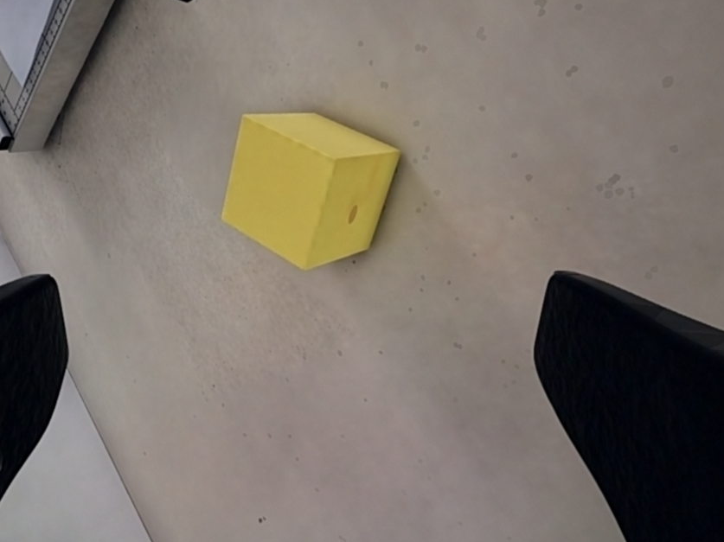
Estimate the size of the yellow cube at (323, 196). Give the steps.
Physical span: about 8.4 cm
Opposite edges: (231, 166), (379, 215)
Span in pixels = sqrt((379 - 231)^2 + (215 - 166)^2) = 156 px
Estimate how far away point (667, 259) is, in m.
0.246
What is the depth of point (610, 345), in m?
0.096
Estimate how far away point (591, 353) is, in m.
0.102
